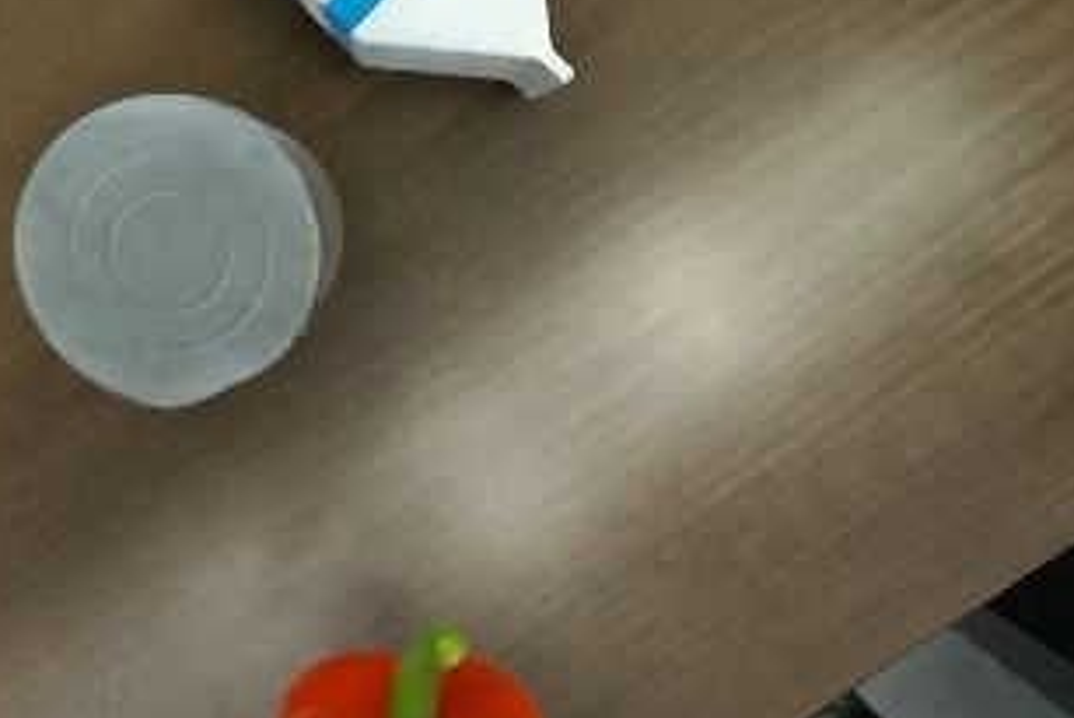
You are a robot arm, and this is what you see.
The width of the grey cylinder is 4.3 centimetres.
